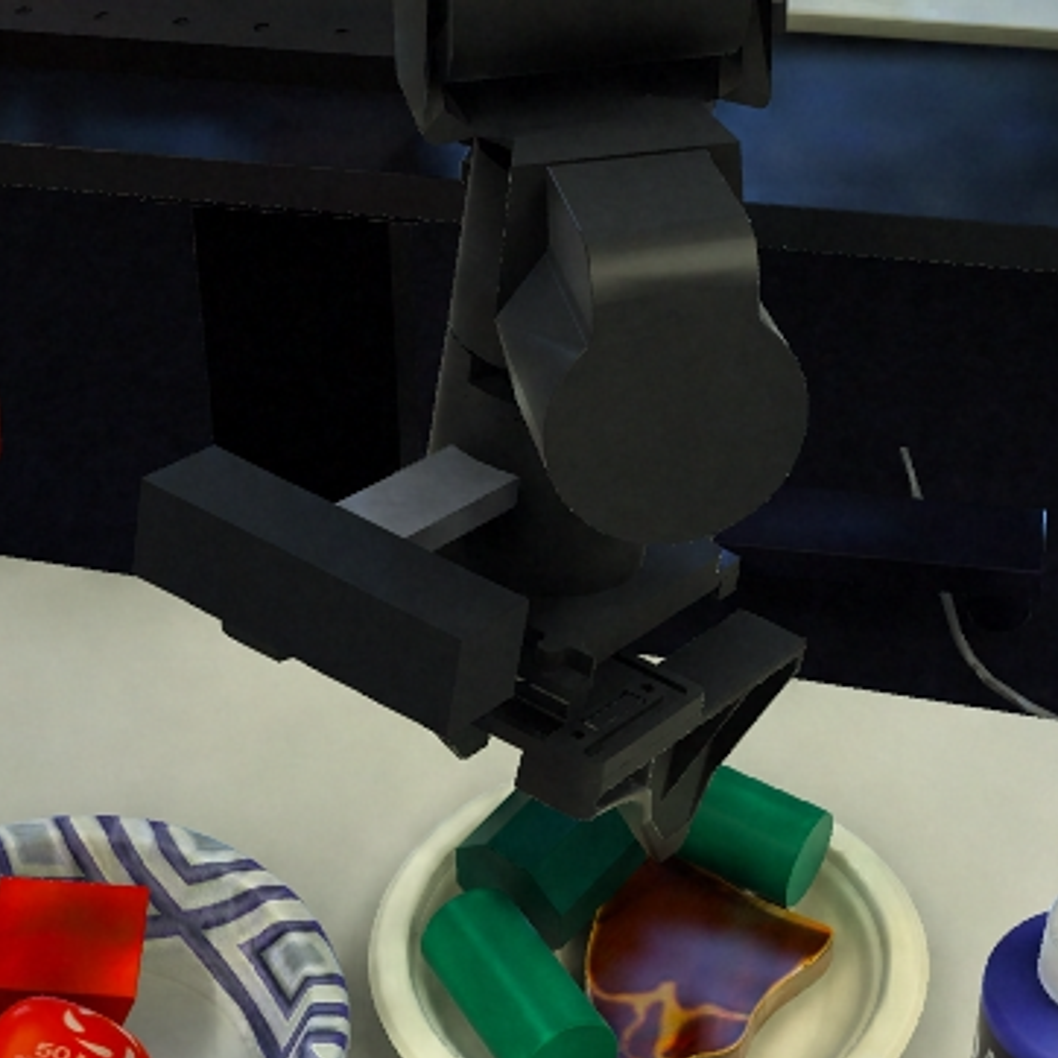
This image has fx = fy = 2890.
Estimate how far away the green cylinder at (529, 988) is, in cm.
75.5
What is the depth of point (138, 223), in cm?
249.8
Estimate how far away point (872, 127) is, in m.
0.882
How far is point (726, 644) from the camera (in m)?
0.735
